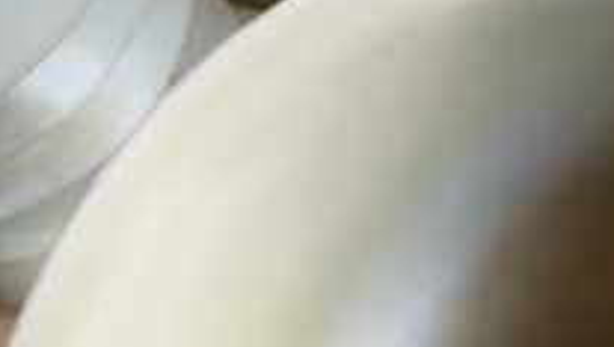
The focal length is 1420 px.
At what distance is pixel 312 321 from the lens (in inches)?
3.79

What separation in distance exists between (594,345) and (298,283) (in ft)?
0.107

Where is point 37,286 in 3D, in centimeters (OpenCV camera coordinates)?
(-1.4, 0.6, 7.7)

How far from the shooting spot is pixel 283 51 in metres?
0.079

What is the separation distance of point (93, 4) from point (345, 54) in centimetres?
12.6

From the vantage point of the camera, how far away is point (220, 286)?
0.281 ft

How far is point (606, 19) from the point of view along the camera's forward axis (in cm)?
8.4

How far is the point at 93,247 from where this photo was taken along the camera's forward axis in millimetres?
77

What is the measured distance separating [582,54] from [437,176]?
13 millimetres

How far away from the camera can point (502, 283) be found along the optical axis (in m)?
0.107

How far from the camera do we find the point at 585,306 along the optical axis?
0.112 metres

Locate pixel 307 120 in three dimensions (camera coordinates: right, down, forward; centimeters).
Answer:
(0.0, -0.3, 8.2)

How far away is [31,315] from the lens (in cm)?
7.6

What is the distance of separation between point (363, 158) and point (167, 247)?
0.015 m

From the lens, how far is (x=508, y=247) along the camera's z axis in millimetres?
104

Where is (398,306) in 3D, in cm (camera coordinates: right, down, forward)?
(0.7, 1.0, 10.3)
